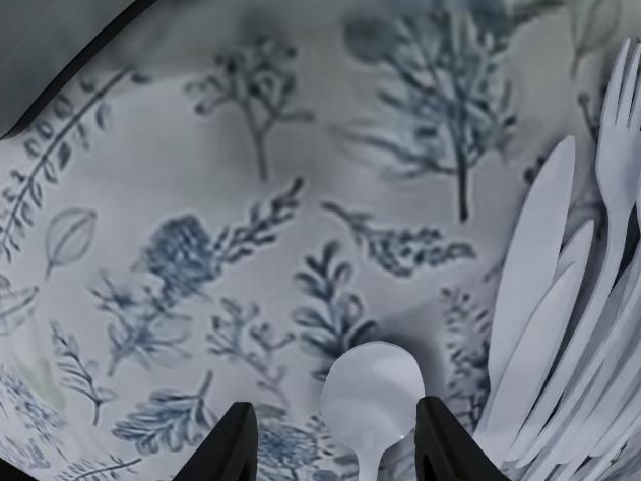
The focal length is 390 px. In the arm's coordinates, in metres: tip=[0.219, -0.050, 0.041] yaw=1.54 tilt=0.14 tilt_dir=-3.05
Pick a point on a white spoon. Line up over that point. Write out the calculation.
White spoon: at (357, 414)
Where the gripper would land: (335, 377)
Gap right in the picture ≈ 0.007 m
Gap up in the picture ≈ -0.020 m
Picture right, in the arm's axes = (cos(yaw), sin(yaw)) = (cos(1.54), sin(1.54)) = (0.031, 1.000)
Picture up, in the arm's axes = (-sin(yaw), cos(yaw)) = (-1.000, 0.031)
Move = gap right * picture right + gap up * picture up = 0.007 * (0.031, 1.000) + (-0.020) * (-1.000, 0.031) = (0.020, 0.006) m
Target = tip + move = (0.219, -0.050) + (0.020, 0.006) = (0.239, -0.044) m
Distance to move = sqrt(0.020^2 + 0.006^2) = 0.021 m
Lined up to begin with (within 0.02 m)? 0.021 >= 0.02, so no
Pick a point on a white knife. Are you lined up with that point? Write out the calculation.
White knife: at (525, 279)
Where the gripper would land: (335, 377)
Gap right in the picture ≈ 0.055 m
Gap up in the picture ≈ 0.030 m
Picture right, in the arm's axes = (cos(yaw), sin(yaw)) = (cos(1.54), sin(1.54)) = (0.031, 1.000)
Picture up, in the arm's axes = (-sin(yaw), cos(yaw)) = (-1.000, 0.031)
Move = gap right * picture right + gap up * picture up = 0.055 * (0.031, 1.000) + 0.030 * (-1.000, 0.031) = (-0.028, 0.056) m
Target = tip + move = (0.219, -0.050) + (-0.028, 0.056) = (0.191, 0.006) m
Distance to move = sqrt((-0.028)^2 + 0.056^2) = 0.063 m
Lined up (within 0.02 m)? 0.063 >= 0.02, so no
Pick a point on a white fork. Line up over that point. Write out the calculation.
White fork: at (625, 167)
Where the gripper would land: (335, 377)
Gap right in the picture ≈ 0.088 m
Gap up in the picture ≈ 0.064 m
Picture right, in the arm's axes = (cos(yaw), sin(yaw)) = (cos(1.54), sin(1.54)) = (0.031, 1.000)
Picture up, in the arm's axes = (-sin(yaw), cos(yaw)) = (-1.000, 0.031)
Move = gap right * picture right + gap up * picture up = 0.088 * (0.031, 1.000) + 0.064 * (-1.000, 0.031) = (-0.061, 0.090) m
Target = tip + move = (0.219, -0.050) + (-0.061, 0.090) = (0.158, 0.040) m
Distance to move = sqrt((-0.061)^2 + 0.090^2) = 0.109 m
Lined up to begin with (within 0.02 m)? 0.109 >= 0.02, so no
